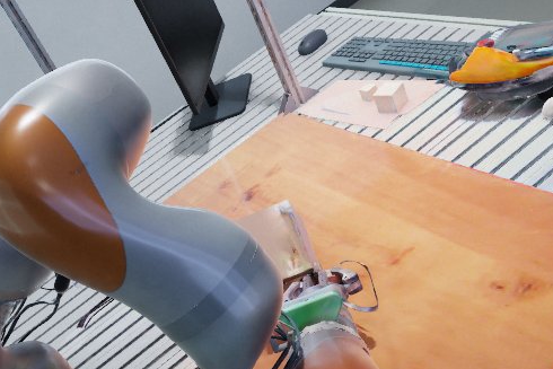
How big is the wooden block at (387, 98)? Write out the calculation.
True span ≈ 7.3 cm
Endpoints: (373, 98), (407, 98)
Span in pixels = 407 - 373 = 34 px
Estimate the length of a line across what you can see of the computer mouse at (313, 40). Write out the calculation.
True span ≈ 9.5 cm
Endpoints: (299, 55), (323, 30)
Span in pixels = sqrt((323 - 299)^2 + (55 - 30)^2) = 35 px
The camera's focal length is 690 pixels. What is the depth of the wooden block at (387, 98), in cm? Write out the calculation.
Distance = focal length * true span / span in pixels = 690 * 7.3 / 34 = 148.1 cm
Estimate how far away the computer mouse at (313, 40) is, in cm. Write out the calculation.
Distance = focal length * true span / span in pixels = 690 * 9.5 / 35 = 187.3 cm
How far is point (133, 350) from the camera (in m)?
1.290
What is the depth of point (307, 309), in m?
0.854
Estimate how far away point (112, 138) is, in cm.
62.5
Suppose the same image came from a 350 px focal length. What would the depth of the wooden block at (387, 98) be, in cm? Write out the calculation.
Distance = focal length * true span / span in pixels = 350 * 7.3 / 34 = 75.1 cm
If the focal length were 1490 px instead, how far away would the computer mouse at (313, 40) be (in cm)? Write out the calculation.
Distance = focal length * true span / span in pixels = 1490 * 9.5 / 35 = 404.4 cm
